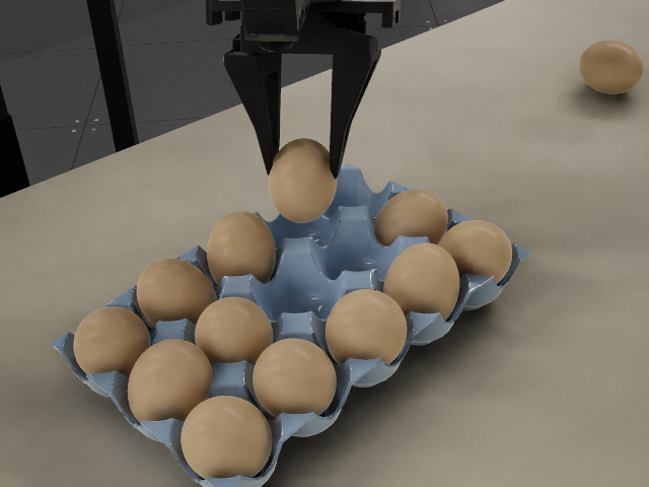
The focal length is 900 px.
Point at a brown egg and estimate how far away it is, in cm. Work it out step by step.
Pixel: (232, 428)
Edges: (180, 437), (271, 435)
Size in pixels = sqrt((271 - 180)**2 + (437 - 435)**2) = 91 px
Physical size ~ 4.3 cm
Depth = focal length * physical size / size in pixels = 900 * 4.3 / 91 = 42.5 cm
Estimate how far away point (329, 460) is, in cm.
44.8
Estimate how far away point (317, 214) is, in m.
0.526
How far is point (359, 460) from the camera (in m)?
0.447
